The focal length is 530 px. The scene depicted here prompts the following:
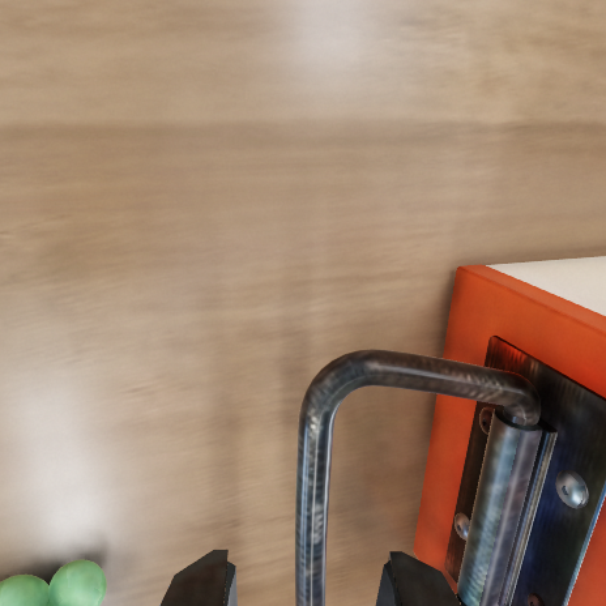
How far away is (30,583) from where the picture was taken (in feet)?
0.452

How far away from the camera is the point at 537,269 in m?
0.162

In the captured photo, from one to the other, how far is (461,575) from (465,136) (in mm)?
124

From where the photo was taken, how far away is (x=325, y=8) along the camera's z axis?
0.125 metres

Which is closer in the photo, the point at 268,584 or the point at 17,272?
the point at 17,272

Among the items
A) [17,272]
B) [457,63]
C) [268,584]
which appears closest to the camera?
[17,272]

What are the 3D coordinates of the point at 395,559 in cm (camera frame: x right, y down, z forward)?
(1.9, 5.3, 10.5)

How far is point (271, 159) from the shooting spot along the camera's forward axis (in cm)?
13.1

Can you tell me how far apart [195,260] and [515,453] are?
92 mm

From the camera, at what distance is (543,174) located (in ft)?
0.527

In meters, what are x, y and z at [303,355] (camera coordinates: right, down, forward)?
(0.000, 0.016, 0.153)

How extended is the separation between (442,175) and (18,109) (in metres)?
0.104

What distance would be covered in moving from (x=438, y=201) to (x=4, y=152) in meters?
0.108

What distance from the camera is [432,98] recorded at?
141 mm

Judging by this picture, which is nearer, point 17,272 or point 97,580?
point 17,272

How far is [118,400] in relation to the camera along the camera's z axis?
0.138 m

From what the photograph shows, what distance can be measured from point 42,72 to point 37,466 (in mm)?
96

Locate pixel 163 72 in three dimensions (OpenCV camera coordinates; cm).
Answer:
(-3.0, -4.9, 11.7)

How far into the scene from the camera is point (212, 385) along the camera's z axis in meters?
0.146

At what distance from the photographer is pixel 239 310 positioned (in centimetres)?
14.2

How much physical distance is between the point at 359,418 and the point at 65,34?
0.417ft

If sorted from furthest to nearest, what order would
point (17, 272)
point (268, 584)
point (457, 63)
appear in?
point (268, 584) > point (457, 63) > point (17, 272)
